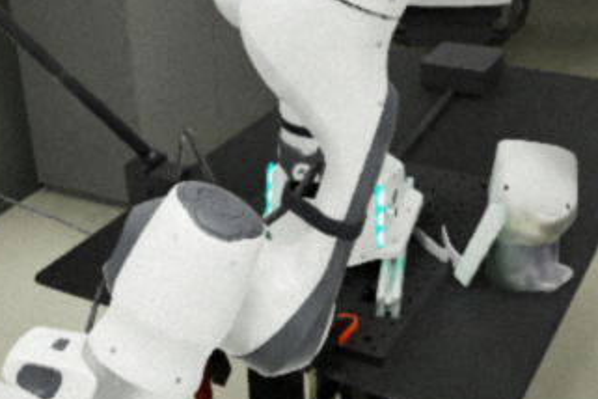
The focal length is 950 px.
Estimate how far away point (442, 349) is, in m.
1.02
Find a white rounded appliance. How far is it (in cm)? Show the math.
Pixel: (516, 217)
Opposite edges: (458, 278), (576, 162)
Size in the image = sqrt((576 - 458)^2 + (278 - 162)^2) = 165 px
True size ≈ 19.7 cm
Distance from the camera = focal length * true size / size in the image = 950 * 19.7 / 165 = 113.4 cm
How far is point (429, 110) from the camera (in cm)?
163.3
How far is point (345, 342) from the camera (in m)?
1.02
